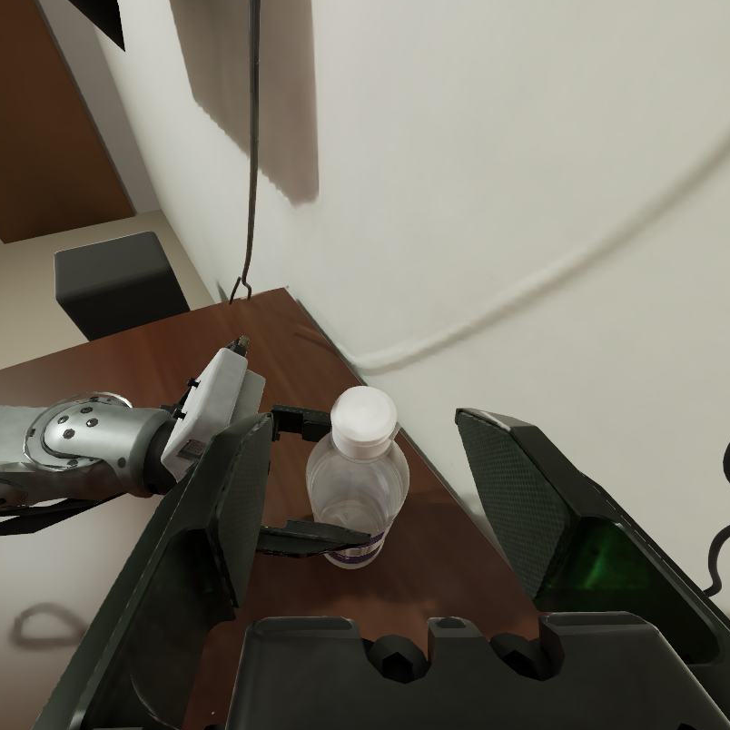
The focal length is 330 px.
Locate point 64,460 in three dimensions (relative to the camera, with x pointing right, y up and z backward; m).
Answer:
(-0.170, -0.055, -0.167)

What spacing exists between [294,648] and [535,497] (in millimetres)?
58

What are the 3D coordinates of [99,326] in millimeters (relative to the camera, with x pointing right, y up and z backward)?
(-829, 113, -956)

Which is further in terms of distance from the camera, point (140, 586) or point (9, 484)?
point (9, 484)

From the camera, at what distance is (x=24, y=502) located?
180 millimetres

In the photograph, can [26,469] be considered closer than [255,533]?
No

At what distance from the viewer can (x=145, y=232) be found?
3.664 ft

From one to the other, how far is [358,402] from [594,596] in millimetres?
108

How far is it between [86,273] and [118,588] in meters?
1.236

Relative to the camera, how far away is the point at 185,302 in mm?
1077

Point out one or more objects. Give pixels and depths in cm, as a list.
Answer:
- clear bottle (334, 495): 17.9 cm

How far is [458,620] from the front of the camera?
2.8 cm

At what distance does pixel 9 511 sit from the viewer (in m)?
0.189

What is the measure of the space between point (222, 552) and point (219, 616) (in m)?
0.019

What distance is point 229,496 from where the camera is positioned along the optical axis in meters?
0.059

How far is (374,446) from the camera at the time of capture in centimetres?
15.2

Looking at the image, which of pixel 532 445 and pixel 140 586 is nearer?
pixel 140 586

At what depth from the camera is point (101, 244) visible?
105.1cm
